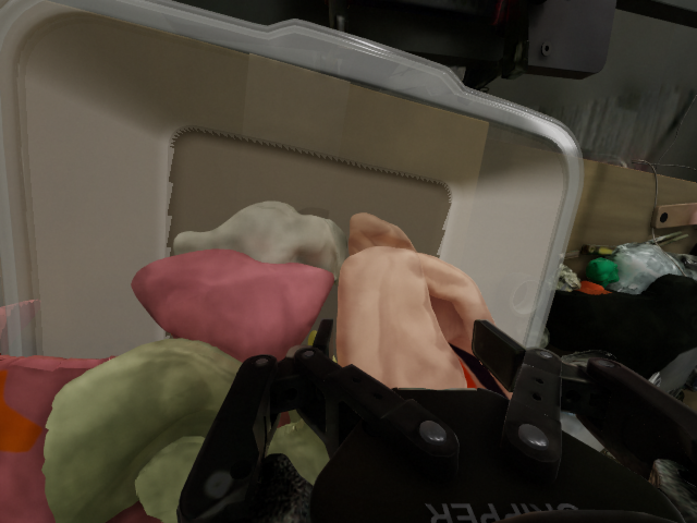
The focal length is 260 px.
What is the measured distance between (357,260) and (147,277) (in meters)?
0.12

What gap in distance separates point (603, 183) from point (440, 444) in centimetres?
80.9

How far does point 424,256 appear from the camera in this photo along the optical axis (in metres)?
0.16

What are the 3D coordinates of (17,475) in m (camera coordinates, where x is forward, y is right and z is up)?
(0.103, -0.130, -0.084)

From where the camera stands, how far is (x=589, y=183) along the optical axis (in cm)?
58.9

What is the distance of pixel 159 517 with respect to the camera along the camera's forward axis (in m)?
0.12

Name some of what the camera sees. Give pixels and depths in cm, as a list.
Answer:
- crumpled plastic bag [636, 256]: 59.3 cm
- pink cloth [291, 296]: 15.0 cm

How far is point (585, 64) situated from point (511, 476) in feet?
1.90

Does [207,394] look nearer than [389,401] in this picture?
No

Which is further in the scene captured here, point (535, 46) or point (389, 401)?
point (535, 46)

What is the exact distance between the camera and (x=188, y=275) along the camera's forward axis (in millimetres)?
131

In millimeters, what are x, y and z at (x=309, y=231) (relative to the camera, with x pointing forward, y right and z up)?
(171, -25, 20)

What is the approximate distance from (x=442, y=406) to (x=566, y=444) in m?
0.03

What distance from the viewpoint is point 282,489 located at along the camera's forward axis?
6.3cm

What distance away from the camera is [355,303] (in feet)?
0.50

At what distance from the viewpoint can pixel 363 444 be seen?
7.0cm

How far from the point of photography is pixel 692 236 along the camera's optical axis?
0.70 meters

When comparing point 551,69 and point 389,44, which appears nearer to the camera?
point 389,44
